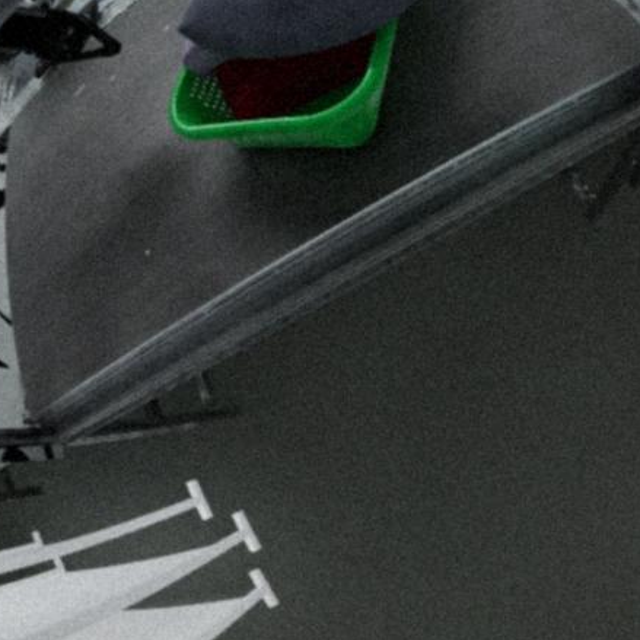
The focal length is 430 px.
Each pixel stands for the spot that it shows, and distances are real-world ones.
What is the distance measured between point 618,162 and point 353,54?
0.596 meters

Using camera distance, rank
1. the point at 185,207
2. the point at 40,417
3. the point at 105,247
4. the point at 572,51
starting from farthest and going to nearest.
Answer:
the point at 40,417
the point at 105,247
the point at 185,207
the point at 572,51

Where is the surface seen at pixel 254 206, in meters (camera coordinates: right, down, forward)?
(-0.081, -0.133, 0.504)

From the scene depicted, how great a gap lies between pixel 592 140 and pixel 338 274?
372mm

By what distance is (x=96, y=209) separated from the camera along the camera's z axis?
62.2cm

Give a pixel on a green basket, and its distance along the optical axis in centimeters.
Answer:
[356, 121], 39.9 centimeters

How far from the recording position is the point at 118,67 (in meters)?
0.662

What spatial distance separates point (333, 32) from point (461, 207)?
253mm

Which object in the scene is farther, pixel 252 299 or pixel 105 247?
pixel 105 247

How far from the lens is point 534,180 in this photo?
1.553 feet

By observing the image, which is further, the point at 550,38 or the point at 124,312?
the point at 124,312

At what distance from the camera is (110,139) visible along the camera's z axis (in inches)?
24.95

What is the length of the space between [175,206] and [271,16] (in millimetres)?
293

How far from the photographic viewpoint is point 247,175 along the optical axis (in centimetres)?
51.2

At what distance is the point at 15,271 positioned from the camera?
0.714m

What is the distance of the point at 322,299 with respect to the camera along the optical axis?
1.868 ft

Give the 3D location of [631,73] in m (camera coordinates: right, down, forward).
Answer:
(0.370, -0.290, 0.363)

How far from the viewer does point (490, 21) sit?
40.6 centimetres
